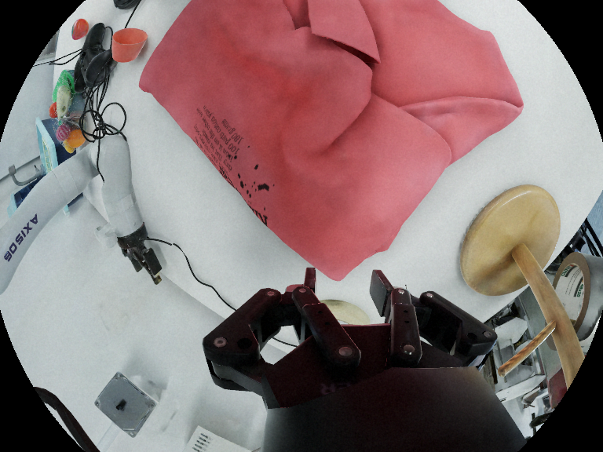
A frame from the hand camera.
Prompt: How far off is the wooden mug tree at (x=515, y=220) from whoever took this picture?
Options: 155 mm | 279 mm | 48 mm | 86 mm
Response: 155 mm

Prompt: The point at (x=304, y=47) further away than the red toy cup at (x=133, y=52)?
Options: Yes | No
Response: No

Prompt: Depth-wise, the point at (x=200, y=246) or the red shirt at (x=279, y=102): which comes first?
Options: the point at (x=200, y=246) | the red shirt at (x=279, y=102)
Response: the red shirt at (x=279, y=102)

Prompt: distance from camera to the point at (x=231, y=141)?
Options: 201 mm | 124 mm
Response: 201 mm

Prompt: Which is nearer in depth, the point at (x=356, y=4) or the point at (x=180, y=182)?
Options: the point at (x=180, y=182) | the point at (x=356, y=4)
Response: the point at (x=356, y=4)

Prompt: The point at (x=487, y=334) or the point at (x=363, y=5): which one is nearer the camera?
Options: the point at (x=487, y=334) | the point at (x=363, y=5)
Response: the point at (x=487, y=334)

